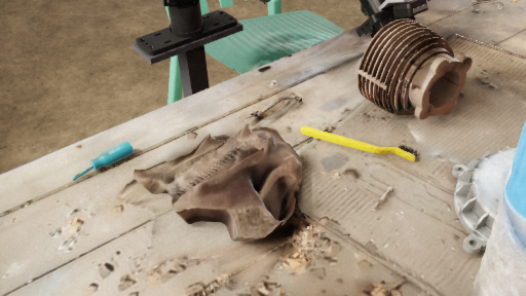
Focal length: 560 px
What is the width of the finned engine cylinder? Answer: Approximately 6.0 inches
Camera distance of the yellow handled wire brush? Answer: Approximately 30.3 inches
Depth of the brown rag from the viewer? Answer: Approximately 28.1 inches
